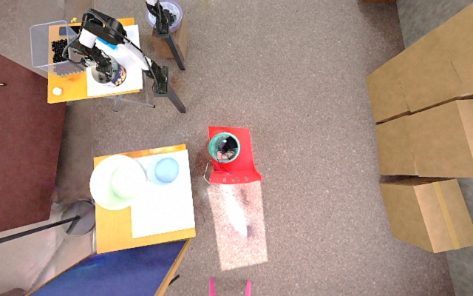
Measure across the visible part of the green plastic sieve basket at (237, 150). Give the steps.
True size ≈ 24.4 cm
Edges: (208, 147), (240, 147)
Size in pixels = 240 − 208 = 32 px
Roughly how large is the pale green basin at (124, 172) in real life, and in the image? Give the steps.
True size ≈ 31.9 cm
Edges: (98, 163), (135, 200)
Size in pixels = √((135 − 98)² + (200 − 163)²) = 52 px
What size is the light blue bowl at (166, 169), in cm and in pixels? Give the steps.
True size ≈ 20.4 cm
Edges: (164, 153), (164, 186)
Size in pixels = 186 − 153 = 33 px
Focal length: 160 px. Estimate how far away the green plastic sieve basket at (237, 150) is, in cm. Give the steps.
Distance from the camera = focal length × true size / size in pixels = 160 × 24.4 / 32 = 122.0 cm
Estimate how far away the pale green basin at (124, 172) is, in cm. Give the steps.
Distance from the camera = focal length × true size / size in pixels = 160 × 31.9 / 52 = 98.2 cm
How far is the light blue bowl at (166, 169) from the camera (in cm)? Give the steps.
Distance from the camera = focal length × true size / size in pixels = 160 × 20.4 / 33 = 98.9 cm
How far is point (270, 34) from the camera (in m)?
1.78
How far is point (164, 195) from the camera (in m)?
1.05
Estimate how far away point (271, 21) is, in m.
1.80
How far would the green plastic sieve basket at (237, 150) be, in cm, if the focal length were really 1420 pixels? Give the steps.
Distance from the camera = focal length × true size / size in pixels = 1420 × 24.4 / 32 = 1082.8 cm
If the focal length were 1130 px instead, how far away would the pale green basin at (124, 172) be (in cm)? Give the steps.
Distance from the camera = focal length × true size / size in pixels = 1130 × 31.9 / 52 = 693.2 cm
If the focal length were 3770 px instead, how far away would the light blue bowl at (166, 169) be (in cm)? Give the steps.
Distance from the camera = focal length × true size / size in pixels = 3770 × 20.4 / 33 = 2330.5 cm
